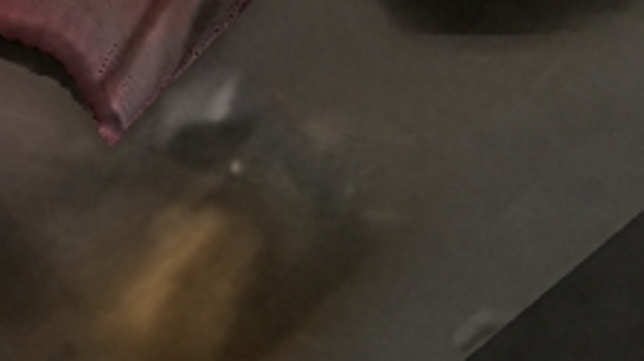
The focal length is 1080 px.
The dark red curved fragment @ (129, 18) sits 73.9 centimetres from the camera.
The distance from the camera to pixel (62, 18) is 73.3 centimetres.
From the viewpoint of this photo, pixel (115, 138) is 77.7 centimetres away.
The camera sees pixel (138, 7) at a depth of 73.9 centimetres.
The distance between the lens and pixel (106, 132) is 77.6 centimetres.
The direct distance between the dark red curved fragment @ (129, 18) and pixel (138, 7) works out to 1.0 centimetres.
